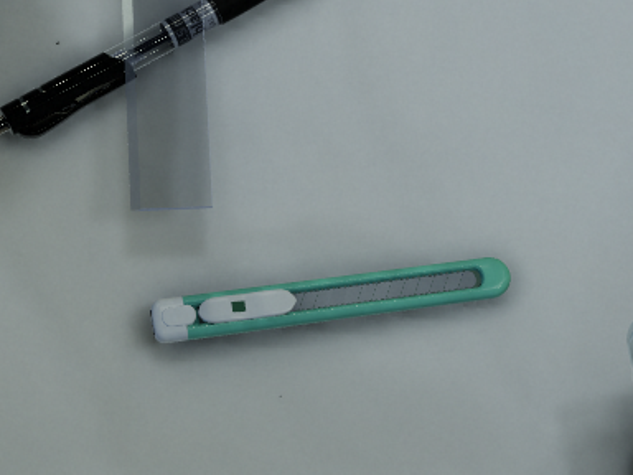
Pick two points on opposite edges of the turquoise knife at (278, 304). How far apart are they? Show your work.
Real size ≈ 12.6 cm
Edges: (151, 322), (510, 274)
Size in pixels = √((510 - 151)² + (322 - 274)²) = 362 px
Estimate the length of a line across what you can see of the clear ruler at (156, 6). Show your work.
Real size ≈ 2.8 cm
Edges: (122, 8), (202, 5)
Size in pixels = √((202 - 122)² + (8 - 5)²) = 80 px
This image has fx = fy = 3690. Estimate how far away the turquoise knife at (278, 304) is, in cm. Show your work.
Distance = focal length × real size / size in pixels = 3690 × 12.6 / 362 = 128.4 cm
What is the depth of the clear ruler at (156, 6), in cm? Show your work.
Distance = focal length × real size / size in pixels = 3690 × 2.8 / 80 = 129.2 cm
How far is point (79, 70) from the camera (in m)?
1.295
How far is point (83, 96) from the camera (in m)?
1.294
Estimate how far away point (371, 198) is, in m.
1.300
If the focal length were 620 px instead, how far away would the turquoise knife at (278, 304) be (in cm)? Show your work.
Distance = focal length × real size / size in pixels = 620 × 12.6 / 362 = 21.6 cm
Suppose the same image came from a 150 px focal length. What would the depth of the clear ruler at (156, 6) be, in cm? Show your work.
Distance = focal length × real size / size in pixels = 150 × 2.8 / 80 = 5.2 cm
